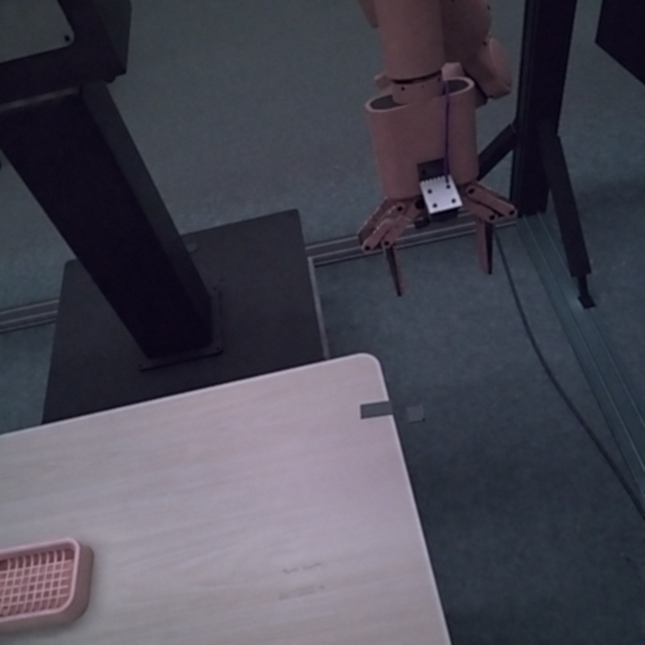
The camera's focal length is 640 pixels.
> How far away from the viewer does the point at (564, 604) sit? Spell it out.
One thousand one hundred ninety-six millimetres
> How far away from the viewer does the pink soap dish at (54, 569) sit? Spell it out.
Seven hundred thirty-one millimetres
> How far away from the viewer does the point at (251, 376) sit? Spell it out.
One thousand two hundred thirty-three millimetres
